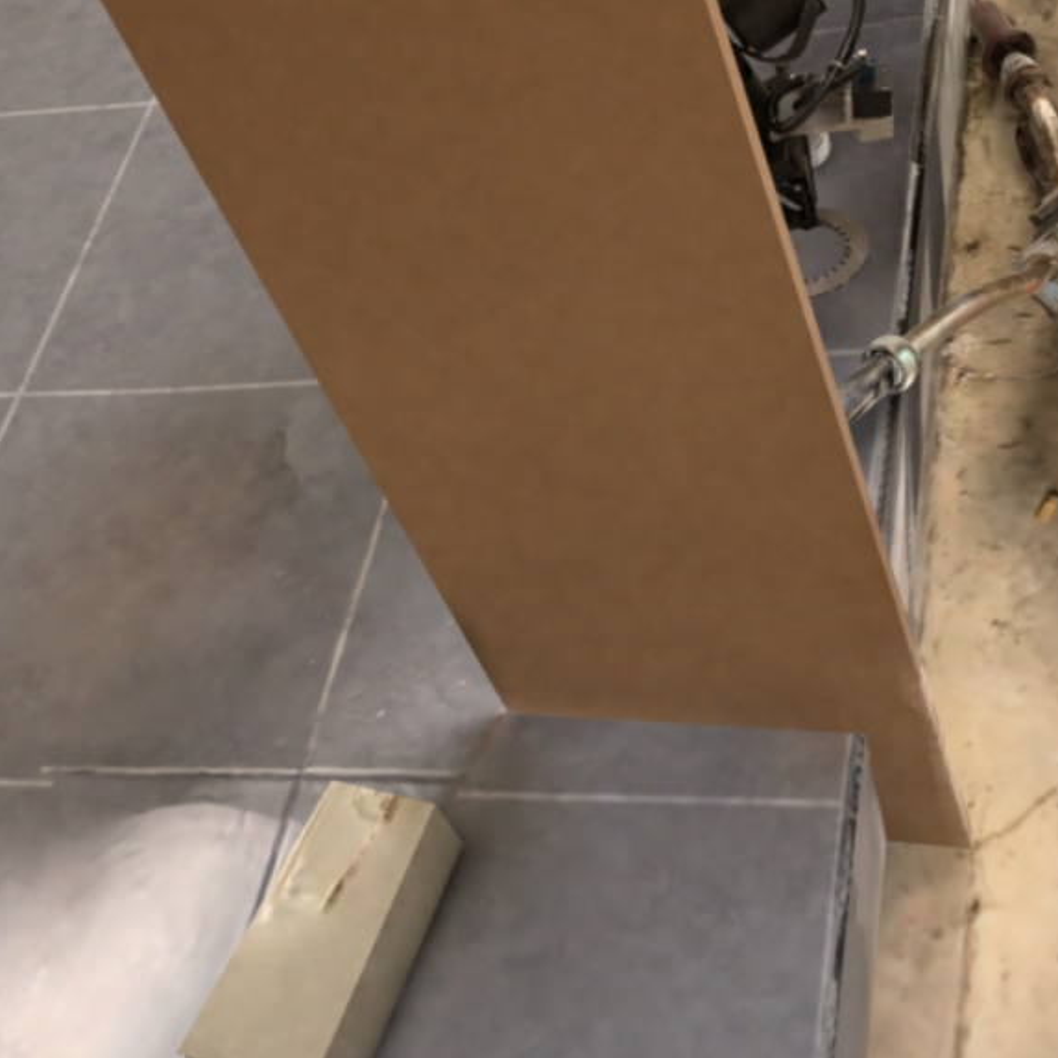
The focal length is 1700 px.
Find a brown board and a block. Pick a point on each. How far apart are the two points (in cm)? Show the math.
Brown board: pixel (523, 388), depth ≈ 94.3 cm
Block: pixel (300, 944), depth ≈ 114.3 cm
Offset across the image ≈ 38.0 cm
Depth offset = 114.3 - 94.3 = 20.0 cm
Total distance = √(offset across the image² + depth offset²) = √(38.0² + 20.0²) = 42.9 cm
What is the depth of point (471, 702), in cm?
129.4
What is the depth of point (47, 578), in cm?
148.7
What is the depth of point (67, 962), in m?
1.258
